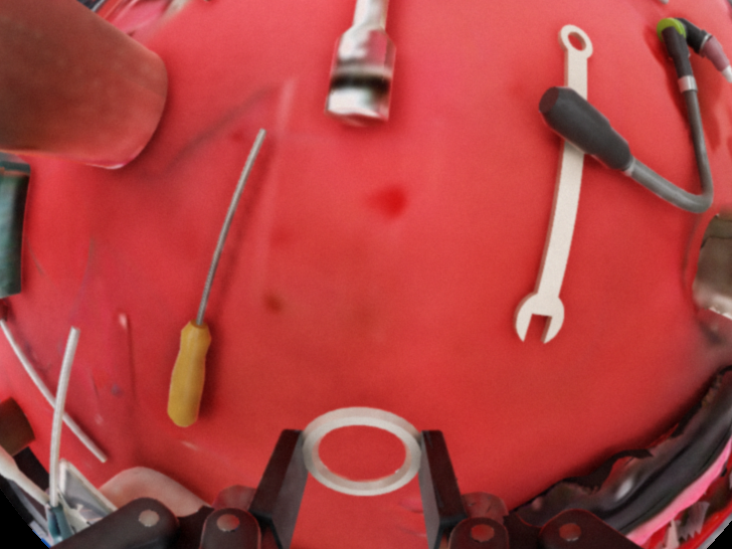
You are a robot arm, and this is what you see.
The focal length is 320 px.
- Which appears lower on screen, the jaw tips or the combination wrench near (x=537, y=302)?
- The jaw tips.
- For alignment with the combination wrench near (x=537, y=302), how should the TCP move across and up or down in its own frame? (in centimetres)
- Right by 7.1 centimetres / up by 4.1 centimetres.
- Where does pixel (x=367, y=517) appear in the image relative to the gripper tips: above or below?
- Below.
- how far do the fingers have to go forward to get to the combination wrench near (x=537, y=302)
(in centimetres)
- 3.3 centimetres.
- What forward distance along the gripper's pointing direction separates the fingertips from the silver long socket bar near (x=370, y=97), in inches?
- 0.6 inches.
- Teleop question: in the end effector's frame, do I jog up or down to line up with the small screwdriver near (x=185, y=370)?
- Up.
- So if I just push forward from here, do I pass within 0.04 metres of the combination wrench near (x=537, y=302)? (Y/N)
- N.
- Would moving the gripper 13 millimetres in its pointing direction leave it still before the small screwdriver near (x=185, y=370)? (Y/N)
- Y.
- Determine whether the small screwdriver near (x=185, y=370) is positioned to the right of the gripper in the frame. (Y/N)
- N.
